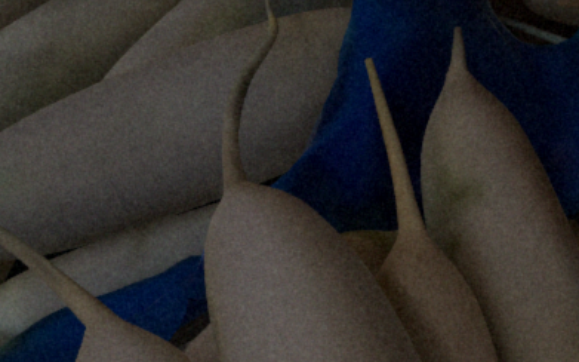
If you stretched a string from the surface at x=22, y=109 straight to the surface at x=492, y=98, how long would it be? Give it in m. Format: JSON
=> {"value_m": 0.265}
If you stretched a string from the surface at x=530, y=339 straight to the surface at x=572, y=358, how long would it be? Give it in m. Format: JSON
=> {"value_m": 0.018}
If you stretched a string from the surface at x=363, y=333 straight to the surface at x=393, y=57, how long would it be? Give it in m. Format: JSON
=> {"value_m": 0.249}
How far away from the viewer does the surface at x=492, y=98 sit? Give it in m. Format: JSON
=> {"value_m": 0.796}
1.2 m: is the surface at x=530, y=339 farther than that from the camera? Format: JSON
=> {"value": false}
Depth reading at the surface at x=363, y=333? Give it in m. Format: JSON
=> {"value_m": 0.627}
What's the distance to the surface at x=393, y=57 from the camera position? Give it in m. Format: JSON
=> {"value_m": 0.850}
